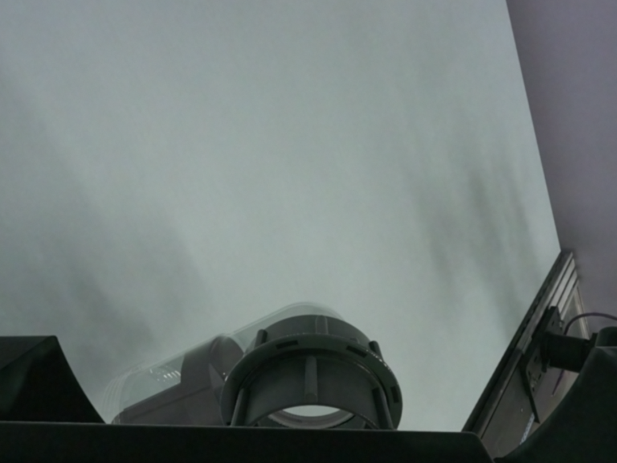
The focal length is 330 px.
Judging by depth only, is the spot at pixel (43, 425) nearer to the viewer than the spot at pixel (285, 203)?
a. Yes
b. No
a
Judging by depth only, is the spot at pixel (163, 249) nearer to the viewer than the spot at pixel (333, 95)?
a. Yes
b. No
a
Judging by depth only, is the spot at pixel (350, 392) nearer to the viewer than the spot at pixel (97, 296)?
a. Yes
b. No
a
Estimate depth: the spot at pixel (73, 273).
a. 19.3 cm
b. 28.8 cm
c. 64.3 cm
d. 43.0 cm
a
